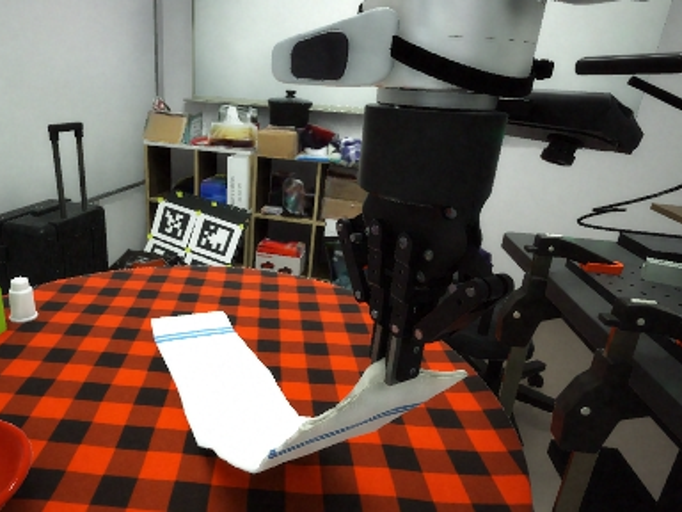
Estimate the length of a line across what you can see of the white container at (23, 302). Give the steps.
Physical size: about 7.8 cm
Endpoints: (23, 277), (23, 321)
Size in pixels = 321 - 277 = 44 px
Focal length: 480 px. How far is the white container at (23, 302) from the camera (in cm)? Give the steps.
Distance from the camera = focal length * physical size / size in pixels = 480 * 7.8 / 44 = 85.1 cm
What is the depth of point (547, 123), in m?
0.267
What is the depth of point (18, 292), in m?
0.810
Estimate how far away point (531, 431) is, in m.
1.775
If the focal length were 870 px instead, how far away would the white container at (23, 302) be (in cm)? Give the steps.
Distance from the camera = focal length * physical size / size in pixels = 870 * 7.8 / 44 = 154.2 cm
